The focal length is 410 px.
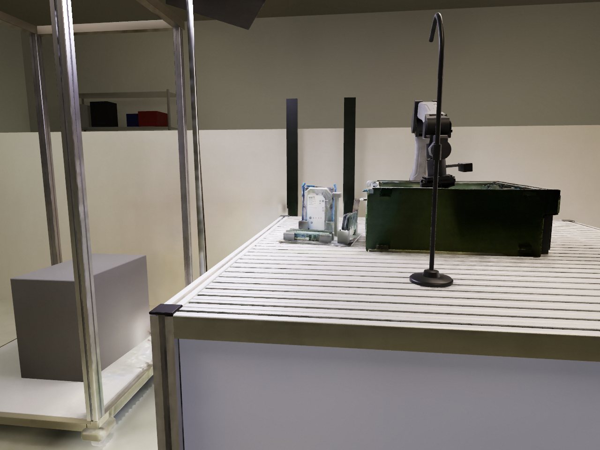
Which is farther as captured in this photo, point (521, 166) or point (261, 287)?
point (521, 166)

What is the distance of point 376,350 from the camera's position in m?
0.629

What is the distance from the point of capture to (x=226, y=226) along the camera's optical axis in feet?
8.282

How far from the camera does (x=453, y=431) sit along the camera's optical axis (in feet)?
2.076

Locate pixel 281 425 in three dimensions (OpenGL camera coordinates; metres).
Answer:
(-0.030, -0.328, -0.669)

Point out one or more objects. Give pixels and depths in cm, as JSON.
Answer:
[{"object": "ram stick", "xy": [306, 234], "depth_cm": 121.0}, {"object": "grey parts holder", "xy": [336, 235], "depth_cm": 128.8}, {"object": "graphics card", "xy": [351, 217], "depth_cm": 120.0}]

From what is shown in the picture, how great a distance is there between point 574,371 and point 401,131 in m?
1.877

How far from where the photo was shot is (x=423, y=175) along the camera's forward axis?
1.588 meters

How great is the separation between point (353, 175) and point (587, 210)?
51.18 inches

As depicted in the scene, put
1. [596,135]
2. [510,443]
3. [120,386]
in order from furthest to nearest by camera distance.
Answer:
1. [596,135]
2. [120,386]
3. [510,443]

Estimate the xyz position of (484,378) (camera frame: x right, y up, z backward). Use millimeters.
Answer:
(277, -231, -614)

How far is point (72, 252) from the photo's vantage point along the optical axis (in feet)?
4.076

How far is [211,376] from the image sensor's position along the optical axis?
2.206 ft

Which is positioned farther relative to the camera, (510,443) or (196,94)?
(196,94)

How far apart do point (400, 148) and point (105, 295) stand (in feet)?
5.489

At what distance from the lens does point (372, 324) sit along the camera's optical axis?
23.91 inches

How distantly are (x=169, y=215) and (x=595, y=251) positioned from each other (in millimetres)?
2178

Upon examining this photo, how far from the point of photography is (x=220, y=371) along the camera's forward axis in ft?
2.194
